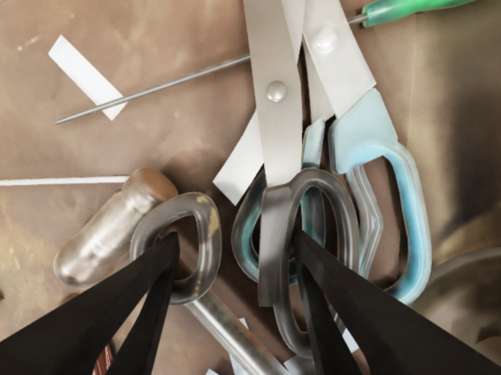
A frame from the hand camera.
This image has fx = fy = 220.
How far is pixel [51, 142] laterally from where the fingertips are? I need it in mm.
Answer:
122 left
What forward advance puts the fingertips level with the thin white strip near [61, 179]? I need it in mm.
Answer:
39
What advance is still needed to bring the fingertips level with the dark grey scissors near [275, 57]? I need it in mm.
Answer:
29
Distance the end effector must still advance to come level with pixel [269, 29]? I need it in mm.
Answer:
34
Operator here: in the gripper camera, should I jog up or down to aim at the thin white strip near [61, 179]?
Answer:
up
In order to align with the thin white strip near [61, 179], should the arm translate left or right?
Answer:
left
